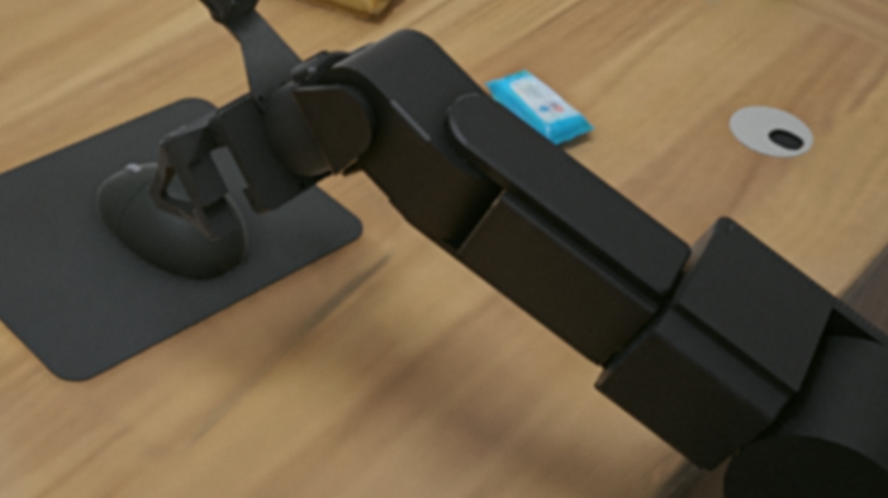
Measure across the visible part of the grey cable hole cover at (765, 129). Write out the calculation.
Physical size: about 6.9 cm
Endpoints: (730, 118), (811, 145)
Apparent size = sqrt((811 - 730)^2 + (145 - 118)^2) = 85 px
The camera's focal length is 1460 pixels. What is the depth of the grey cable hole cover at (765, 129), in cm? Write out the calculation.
Depth = focal length * physical size / apparent size = 1460 * 6.9 / 85 = 118.5 cm
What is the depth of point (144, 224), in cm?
98.8
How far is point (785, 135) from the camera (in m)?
1.211
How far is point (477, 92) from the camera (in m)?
0.798
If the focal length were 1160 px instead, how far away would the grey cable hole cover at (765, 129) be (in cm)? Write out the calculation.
Depth = focal length * physical size / apparent size = 1160 * 6.9 / 85 = 94.2 cm
